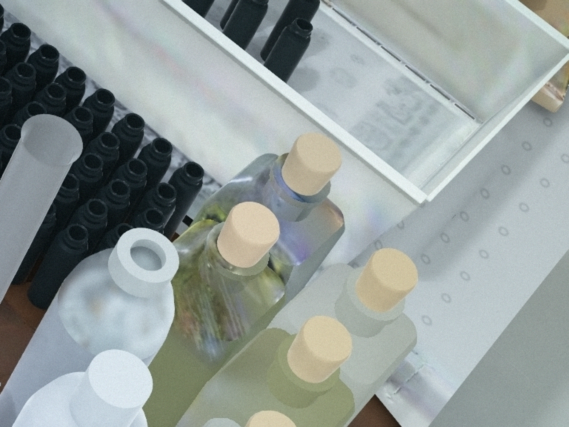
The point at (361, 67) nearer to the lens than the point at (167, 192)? No.
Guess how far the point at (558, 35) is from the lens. About 1210 millimeters.
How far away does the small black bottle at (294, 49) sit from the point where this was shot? About 1140 millimeters.
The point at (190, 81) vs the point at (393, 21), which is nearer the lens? The point at (190, 81).
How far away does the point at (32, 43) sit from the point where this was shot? About 1126 millimeters.
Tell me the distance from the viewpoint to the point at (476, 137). About 1176 millimeters.
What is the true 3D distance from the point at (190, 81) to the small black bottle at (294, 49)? About 83 millimeters.
